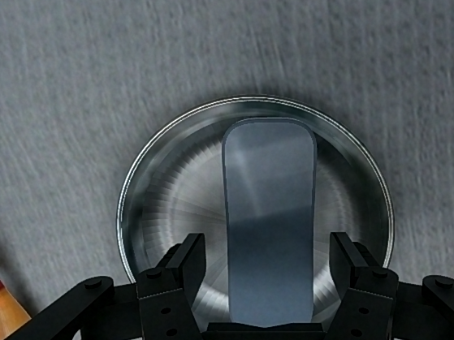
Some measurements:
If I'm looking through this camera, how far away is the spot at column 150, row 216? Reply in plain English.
About 16.3 cm.
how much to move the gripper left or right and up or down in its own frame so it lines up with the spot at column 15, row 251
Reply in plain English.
It's 14.3 cm left and 1.0 cm down in the gripper's frame.
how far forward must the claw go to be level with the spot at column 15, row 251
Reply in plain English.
1.8 cm or so.
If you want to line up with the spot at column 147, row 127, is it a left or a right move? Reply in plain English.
My answer: left.
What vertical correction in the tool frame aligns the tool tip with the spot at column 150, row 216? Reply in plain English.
Nudge it 1.3 cm up.
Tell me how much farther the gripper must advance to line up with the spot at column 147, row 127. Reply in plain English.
Something like 1.8 cm.
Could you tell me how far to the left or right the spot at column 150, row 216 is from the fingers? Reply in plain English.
Probably 6.1 cm left.
